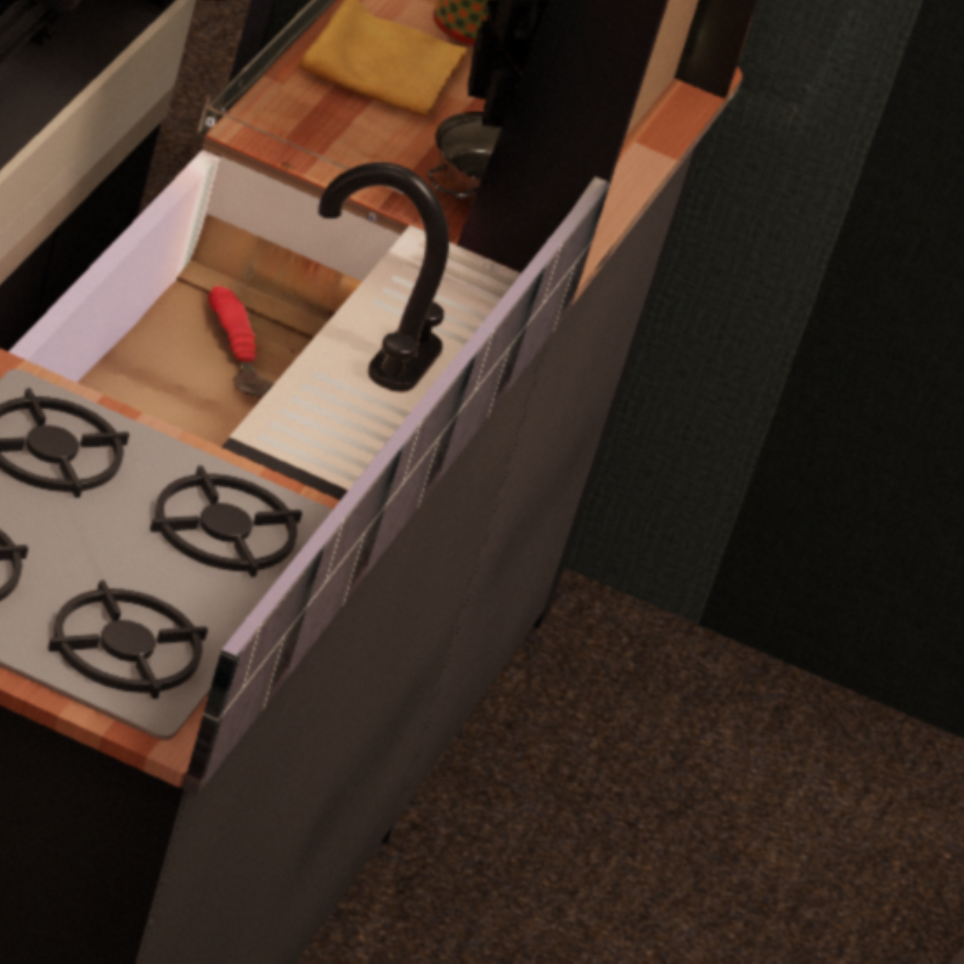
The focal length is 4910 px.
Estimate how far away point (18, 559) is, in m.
3.036
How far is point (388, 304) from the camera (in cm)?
338.7
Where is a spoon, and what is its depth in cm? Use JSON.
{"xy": [247, 376], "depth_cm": 345.3}
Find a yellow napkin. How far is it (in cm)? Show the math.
Position in the image: (351, 48)
Opposite edges: (323, 31), (443, 85)
Span in pixels = √((443 - 323)² + (85 - 31)²) = 132 px
Real span ≈ 9.8 cm
Depth = focal length · real span / span in pixels = 4910 · 9.8 / 132 = 364.5 cm
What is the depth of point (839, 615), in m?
4.041
